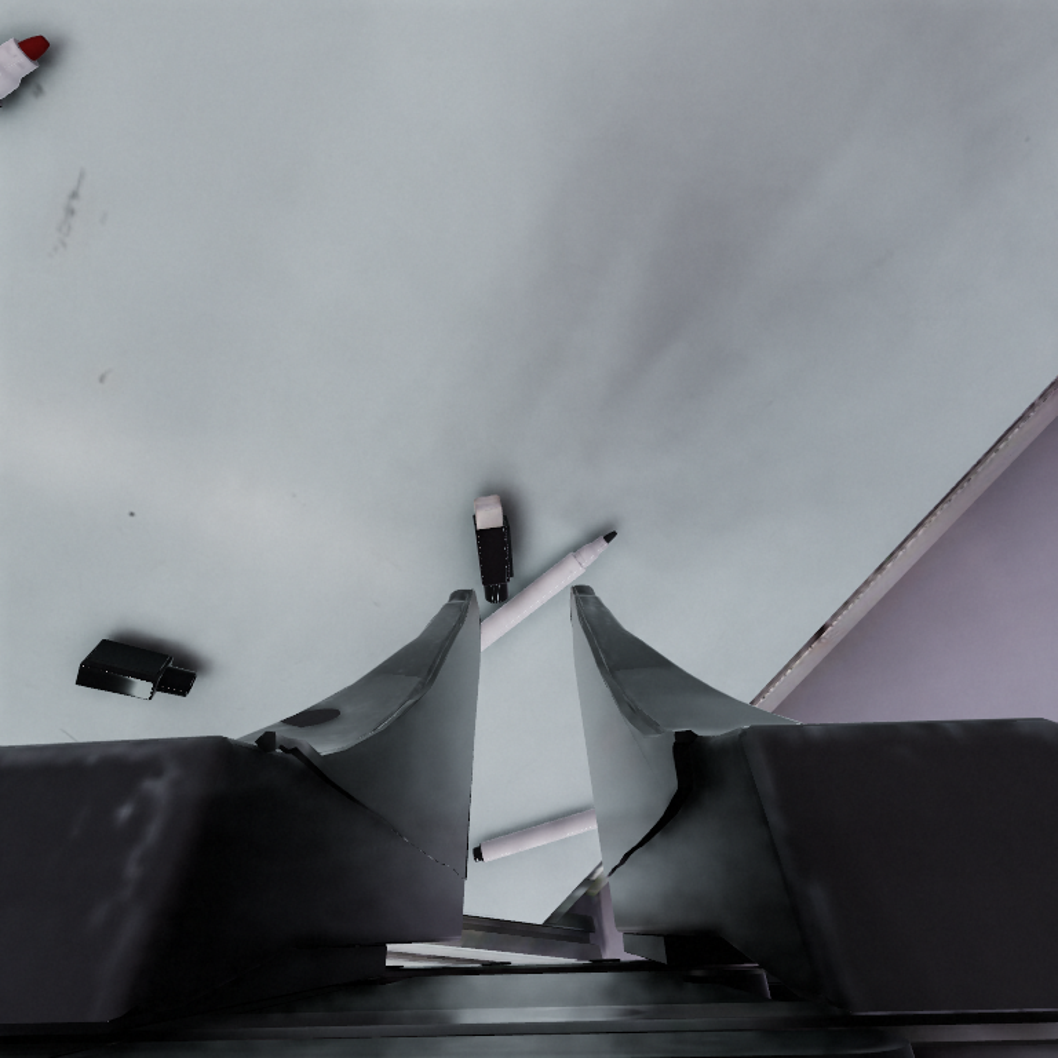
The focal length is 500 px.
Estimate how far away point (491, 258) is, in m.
0.147
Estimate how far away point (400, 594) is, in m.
0.193
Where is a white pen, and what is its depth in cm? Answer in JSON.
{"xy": [528, 841], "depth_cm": 26.6}
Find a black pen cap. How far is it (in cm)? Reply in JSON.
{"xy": [485, 524], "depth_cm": 17.1}
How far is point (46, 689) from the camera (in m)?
0.186
